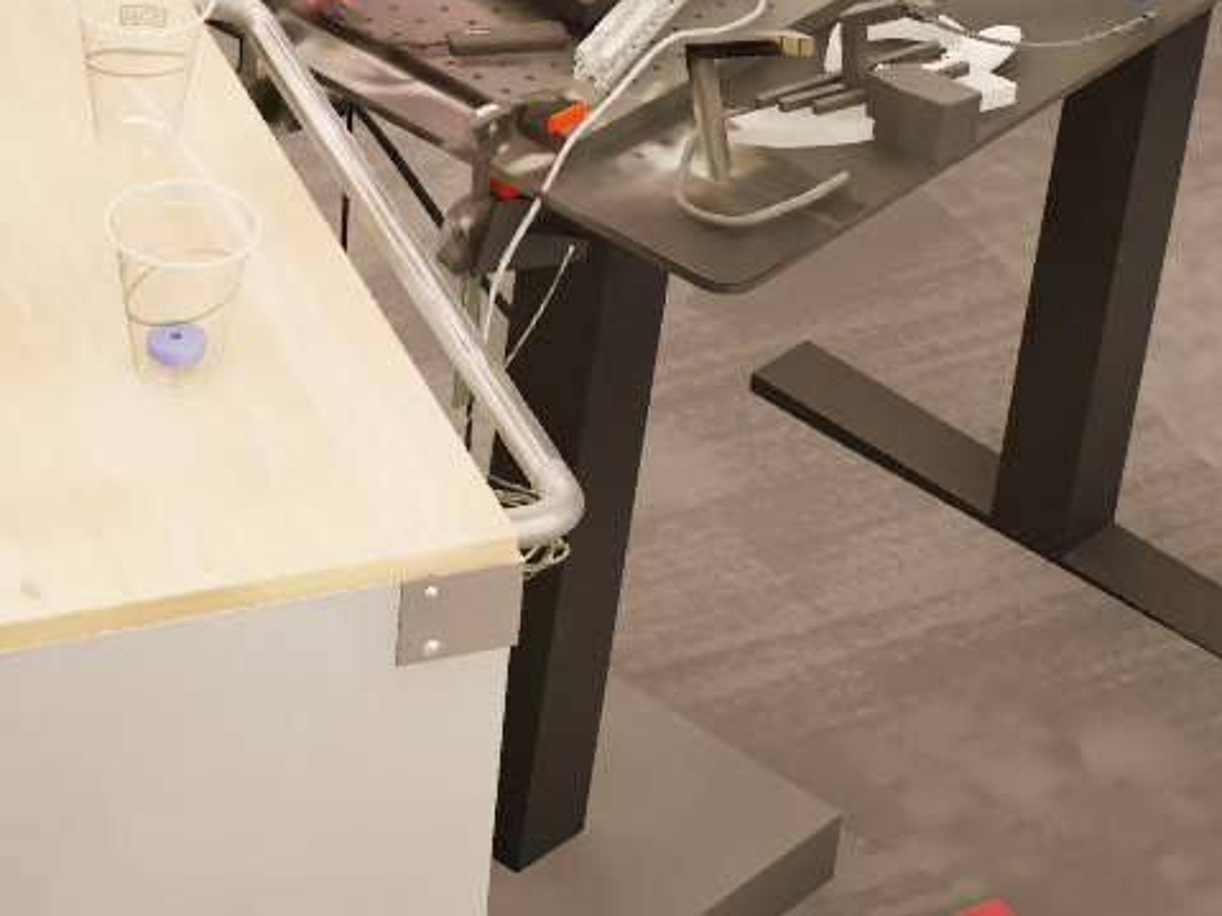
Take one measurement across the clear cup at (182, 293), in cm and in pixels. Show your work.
True span ≈ 13.0 cm
Endpoints: (182, 179), (182, 392)
Span in the image = 392 − 179 = 213 px
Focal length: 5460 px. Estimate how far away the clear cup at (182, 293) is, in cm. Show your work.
Distance = focal length × true span ÷ span in the image = 5460 × 13.0 ÷ 213 = 333.2 cm
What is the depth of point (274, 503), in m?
3.235
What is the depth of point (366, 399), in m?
3.331
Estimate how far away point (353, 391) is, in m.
3.337
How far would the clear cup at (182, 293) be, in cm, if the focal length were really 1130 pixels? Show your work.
Distance = focal length × true span ÷ span in the image = 1130 × 13.0 ÷ 213 = 69.0 cm
